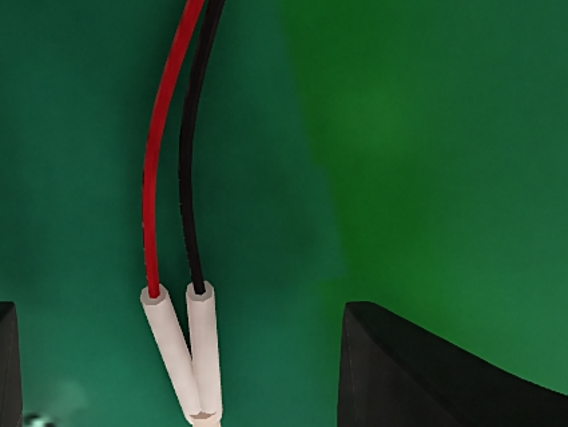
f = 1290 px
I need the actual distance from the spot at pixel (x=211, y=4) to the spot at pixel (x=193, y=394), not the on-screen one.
53mm

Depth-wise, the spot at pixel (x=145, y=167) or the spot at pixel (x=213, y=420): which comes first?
the spot at pixel (x=145, y=167)

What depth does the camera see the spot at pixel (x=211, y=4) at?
100mm

